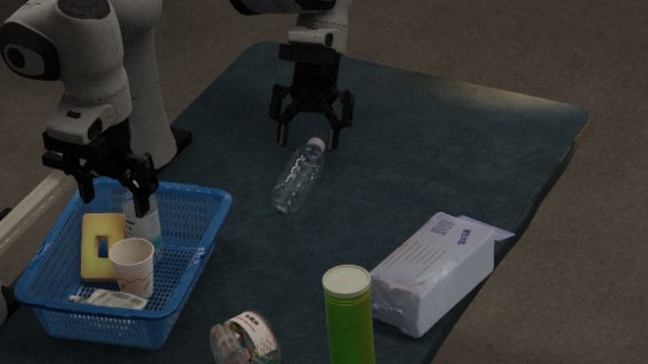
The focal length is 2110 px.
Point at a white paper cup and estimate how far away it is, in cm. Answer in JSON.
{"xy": [134, 263], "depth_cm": 337.4}
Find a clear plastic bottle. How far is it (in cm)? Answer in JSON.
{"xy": [300, 161], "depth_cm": 352.9}
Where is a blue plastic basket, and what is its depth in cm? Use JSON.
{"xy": [58, 312], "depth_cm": 320.4}
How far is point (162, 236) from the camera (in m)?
3.466
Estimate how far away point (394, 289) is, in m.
3.189
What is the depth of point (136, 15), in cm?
337.3
